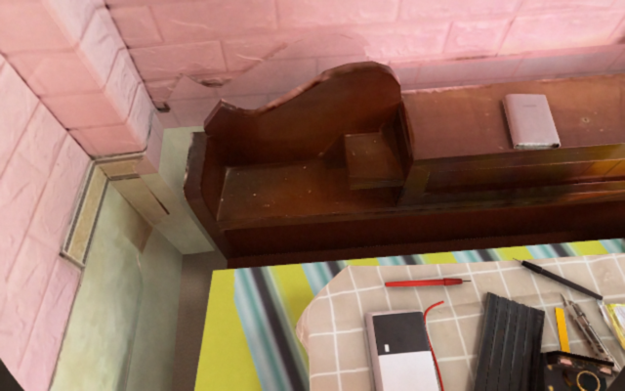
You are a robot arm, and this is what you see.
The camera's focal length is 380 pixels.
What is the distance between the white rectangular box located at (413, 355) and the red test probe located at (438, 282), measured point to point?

approximately 10.0 cm

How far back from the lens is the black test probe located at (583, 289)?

approximately 47.4 cm

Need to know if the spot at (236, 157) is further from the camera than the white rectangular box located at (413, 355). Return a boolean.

true

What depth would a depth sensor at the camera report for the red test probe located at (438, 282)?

approximately 47.9 cm

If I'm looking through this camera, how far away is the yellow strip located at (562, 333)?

approximately 45.6 cm

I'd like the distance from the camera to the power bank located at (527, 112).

approximately 58.0 cm

